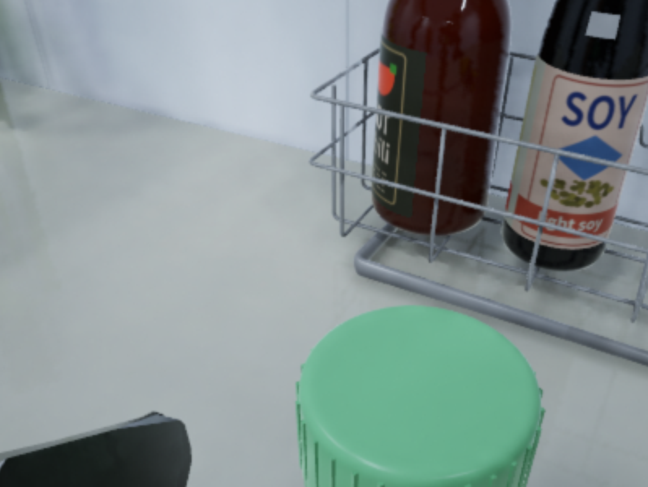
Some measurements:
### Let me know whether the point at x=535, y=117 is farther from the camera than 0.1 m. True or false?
true

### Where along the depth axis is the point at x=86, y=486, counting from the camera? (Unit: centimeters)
7.9 cm

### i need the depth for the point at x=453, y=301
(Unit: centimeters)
29.8 cm

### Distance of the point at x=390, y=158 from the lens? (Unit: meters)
0.301 m

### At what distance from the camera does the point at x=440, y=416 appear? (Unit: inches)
3.5 in

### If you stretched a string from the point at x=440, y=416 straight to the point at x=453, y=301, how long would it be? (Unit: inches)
8.4 in

